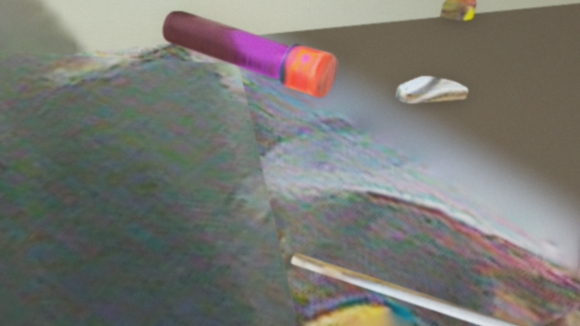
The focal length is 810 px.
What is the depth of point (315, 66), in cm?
36.7
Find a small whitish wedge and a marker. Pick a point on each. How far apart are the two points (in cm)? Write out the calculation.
Small whitish wedge: at (424, 92), depth ≈ 37.2 cm
Marker: at (228, 41), depth ≈ 38.6 cm
Gap in the image plane ≈ 9.2 cm
Depth gap = 38.6 - 37.2 = 1.4 cm
Straight-line distance = √(gap in the image plane² + depth gap²) = √(9.2² + 1.4²) = 9.3 cm
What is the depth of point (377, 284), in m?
0.30
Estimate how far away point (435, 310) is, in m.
0.29
